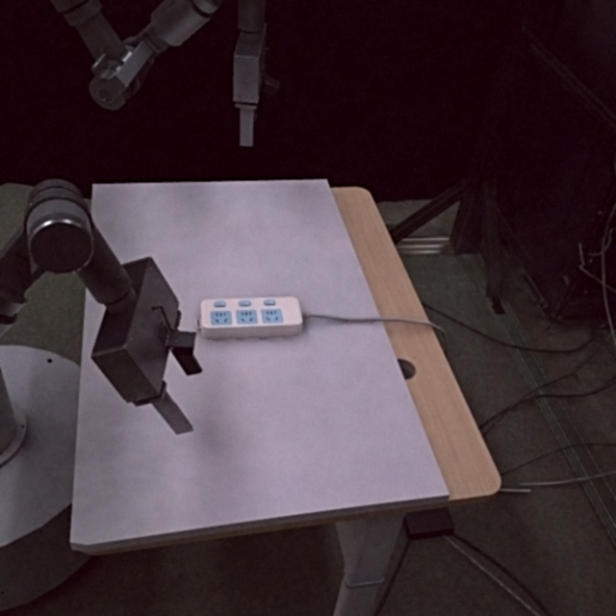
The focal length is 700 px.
depth of the white power strip at 284,312 = 1.16 metres.
depth of point 113,106 = 1.27 metres.
depth of point 544,282 = 2.21 metres.
depth of point 456,377 = 2.01 metres.
depth of point 50,245 = 0.67 metres.
